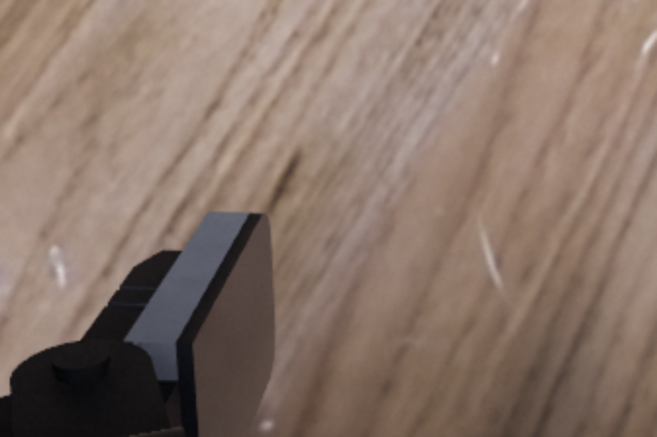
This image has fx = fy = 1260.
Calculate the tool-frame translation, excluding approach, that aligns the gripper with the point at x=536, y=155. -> right 0.009 meters / down 0.023 meters
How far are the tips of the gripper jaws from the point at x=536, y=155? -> around 0.122 meters
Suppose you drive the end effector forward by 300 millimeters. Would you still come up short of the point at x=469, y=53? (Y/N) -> N
